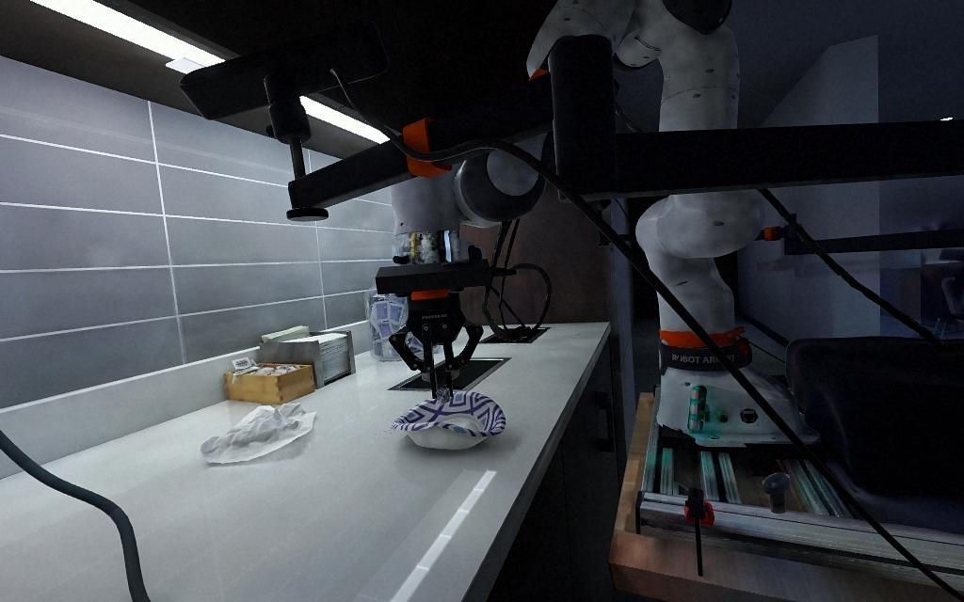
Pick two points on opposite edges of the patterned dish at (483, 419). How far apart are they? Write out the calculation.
Physical size ≈ 13.8 cm
Opposite edges: (405, 432), (502, 411)
Size in the image = sqrt((502 - 405)^2 + (432 - 411)^2) = 99 px
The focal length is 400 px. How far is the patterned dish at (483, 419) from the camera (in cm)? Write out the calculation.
Distance = focal length * physical size / size in the image = 400 * 13.8 / 99 = 55.8 cm
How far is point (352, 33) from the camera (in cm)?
31.0
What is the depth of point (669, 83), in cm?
63.0
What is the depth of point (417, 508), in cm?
41.9
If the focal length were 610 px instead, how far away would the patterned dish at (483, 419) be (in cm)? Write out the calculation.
Distance = focal length * physical size / size in the image = 610 * 13.8 / 99 = 85.0 cm
